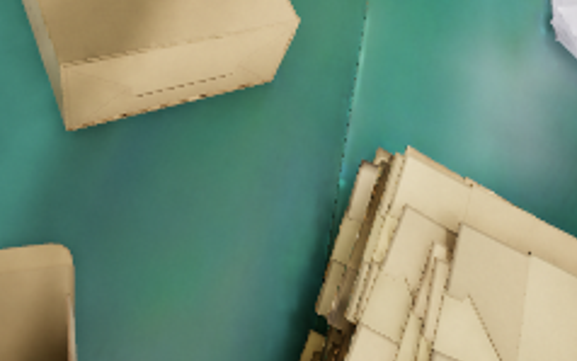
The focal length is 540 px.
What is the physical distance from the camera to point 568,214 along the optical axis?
0.51m

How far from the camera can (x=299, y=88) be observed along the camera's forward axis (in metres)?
0.48

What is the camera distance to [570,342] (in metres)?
0.35

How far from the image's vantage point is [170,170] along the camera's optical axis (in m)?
0.42

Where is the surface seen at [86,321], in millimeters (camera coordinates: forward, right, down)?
(371, -123, 84)

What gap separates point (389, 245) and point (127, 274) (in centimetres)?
17.4

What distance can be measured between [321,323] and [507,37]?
394mm

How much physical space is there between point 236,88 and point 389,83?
151 millimetres

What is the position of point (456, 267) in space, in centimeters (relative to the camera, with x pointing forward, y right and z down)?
(34.9, 10.9, 5.5)

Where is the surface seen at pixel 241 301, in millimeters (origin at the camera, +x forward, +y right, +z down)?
(400, -30, 82)

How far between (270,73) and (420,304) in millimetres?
228

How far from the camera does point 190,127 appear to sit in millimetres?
439

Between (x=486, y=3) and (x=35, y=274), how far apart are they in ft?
1.72

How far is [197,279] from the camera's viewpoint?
0.40 meters

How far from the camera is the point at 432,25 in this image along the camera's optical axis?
0.56 metres

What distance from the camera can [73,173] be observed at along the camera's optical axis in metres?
0.40

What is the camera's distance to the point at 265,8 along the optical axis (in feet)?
1.29
